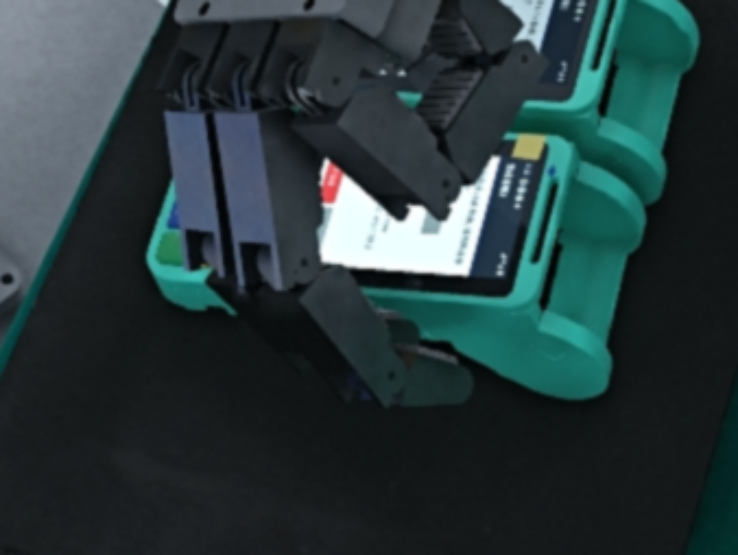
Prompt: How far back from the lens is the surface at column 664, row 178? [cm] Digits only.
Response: 104.1

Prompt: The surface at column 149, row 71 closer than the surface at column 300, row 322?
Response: nope

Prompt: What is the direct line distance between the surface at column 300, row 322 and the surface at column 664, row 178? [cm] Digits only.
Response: 20.4

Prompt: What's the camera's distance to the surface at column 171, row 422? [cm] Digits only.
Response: 99.9

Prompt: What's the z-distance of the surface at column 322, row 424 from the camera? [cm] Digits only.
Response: 100.1

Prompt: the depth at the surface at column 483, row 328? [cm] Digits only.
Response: 98.2

